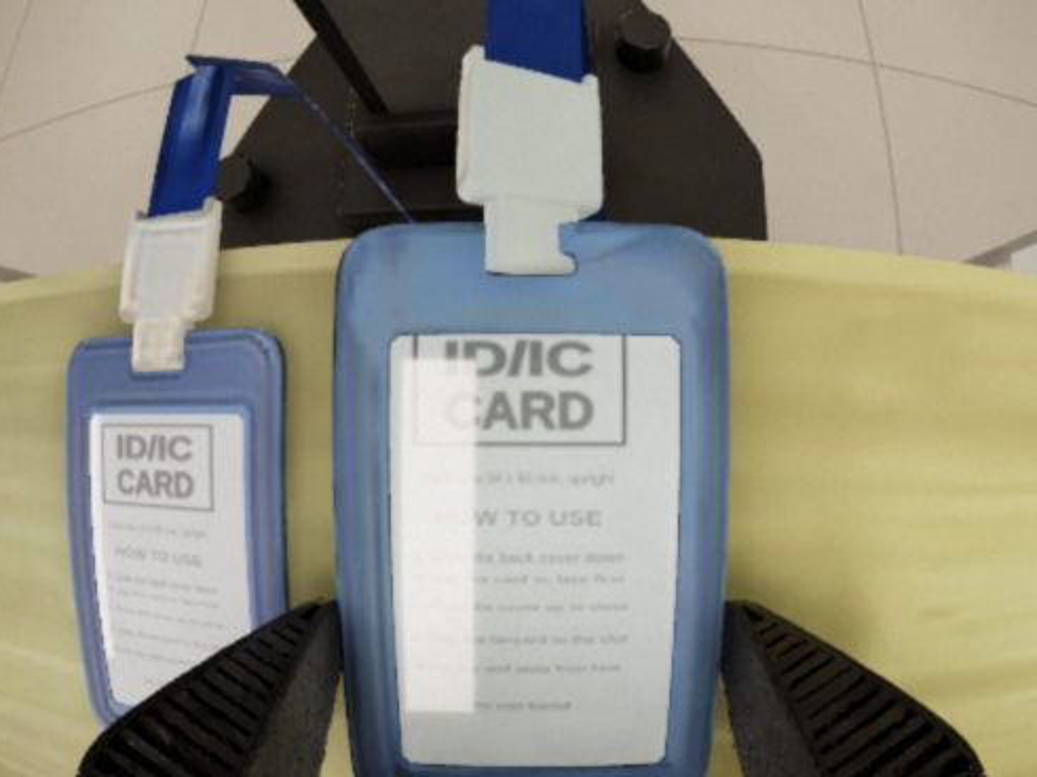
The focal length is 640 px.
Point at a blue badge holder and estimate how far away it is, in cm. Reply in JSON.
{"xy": [579, 680], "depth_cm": 10.7}
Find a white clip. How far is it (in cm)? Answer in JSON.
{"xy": [529, 134], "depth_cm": 10.1}
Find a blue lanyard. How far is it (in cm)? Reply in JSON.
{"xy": [531, 20], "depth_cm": 10.3}
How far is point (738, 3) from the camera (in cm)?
83.9
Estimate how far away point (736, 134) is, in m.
0.562
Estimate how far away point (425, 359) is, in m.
0.106
